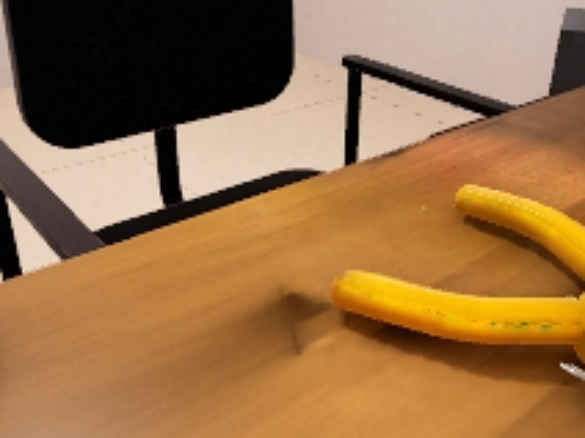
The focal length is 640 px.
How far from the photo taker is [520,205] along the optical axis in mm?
285

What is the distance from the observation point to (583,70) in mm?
693

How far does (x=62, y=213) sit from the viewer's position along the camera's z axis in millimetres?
522

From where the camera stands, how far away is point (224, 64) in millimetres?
875

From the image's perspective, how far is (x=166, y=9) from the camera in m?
0.791

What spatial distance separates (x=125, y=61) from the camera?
78.7 centimetres

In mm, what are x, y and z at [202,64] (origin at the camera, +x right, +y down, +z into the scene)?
(-119, -209, 854)

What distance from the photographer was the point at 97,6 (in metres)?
0.738

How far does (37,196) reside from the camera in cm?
54.7

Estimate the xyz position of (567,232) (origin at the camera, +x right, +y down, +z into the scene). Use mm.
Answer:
(114, 5, 263)

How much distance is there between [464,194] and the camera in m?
0.303

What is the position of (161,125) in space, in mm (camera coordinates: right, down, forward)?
(-173, -127, 855)
